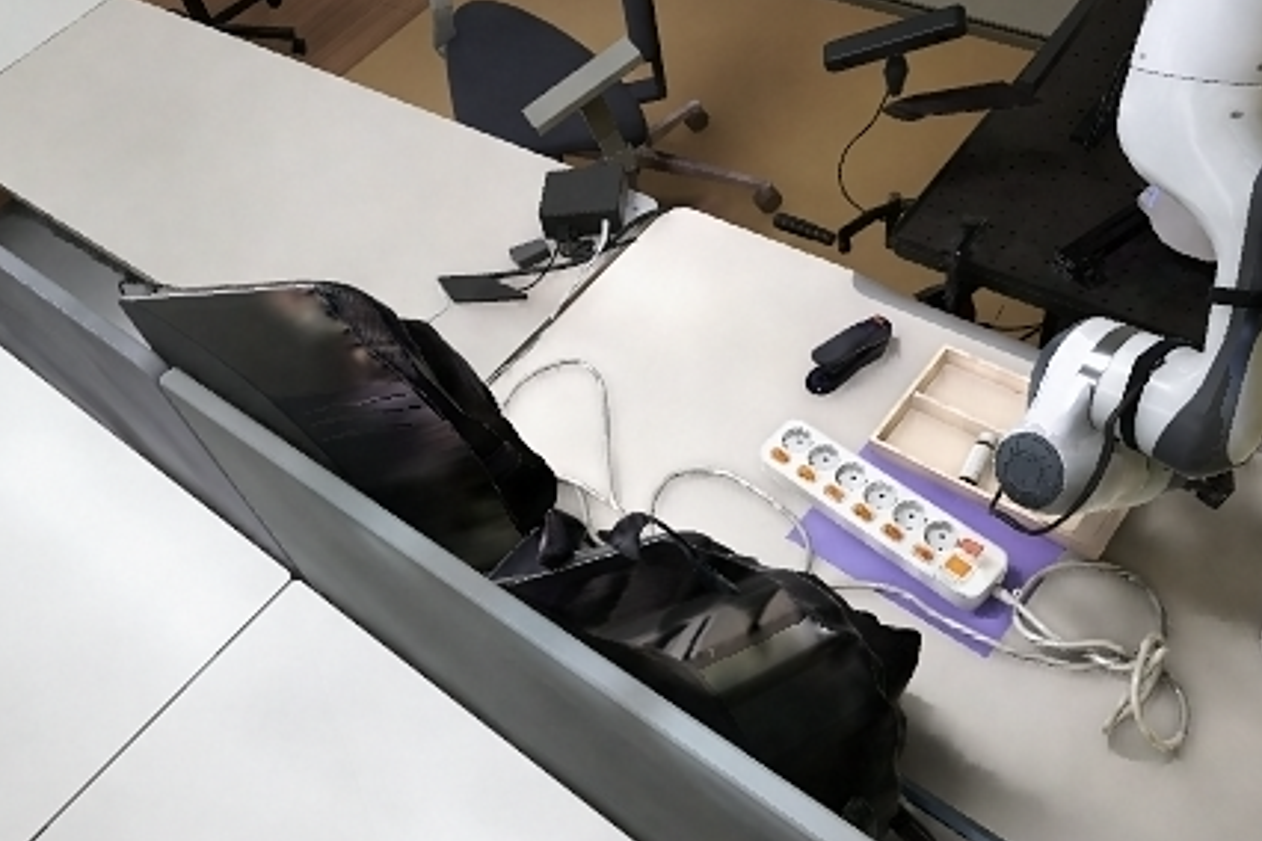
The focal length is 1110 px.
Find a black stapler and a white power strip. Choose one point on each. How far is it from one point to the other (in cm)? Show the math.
Black stapler: pixel (866, 350), depth ~ 144.8 cm
White power strip: pixel (828, 478), depth ~ 132.0 cm
Offset across the image ~ 18.2 cm
Depth offset = 144.8 - 132.0 = 12.8 cm
Total distance = sqrt(offset across the image**2 + depth offset**2) = sqrt(18.2**2 + 12.8**2) = 22.3 cm
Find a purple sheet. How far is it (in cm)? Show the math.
Pixel: (851, 558)
Edges: (805, 528), (1006, 627)
Size in the image = sqrt((1006 - 805)**2 + (627 - 528)**2) = 224 px
Real size ~ 24.6 cm
Depth = focal length * real size / size in the image = 1110 * 24.6 / 224 = 121.9 cm
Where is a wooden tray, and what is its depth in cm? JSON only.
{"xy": [934, 398], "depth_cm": 140.1}
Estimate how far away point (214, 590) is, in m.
1.461
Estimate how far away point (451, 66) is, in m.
2.653
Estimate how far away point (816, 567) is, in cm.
129.8
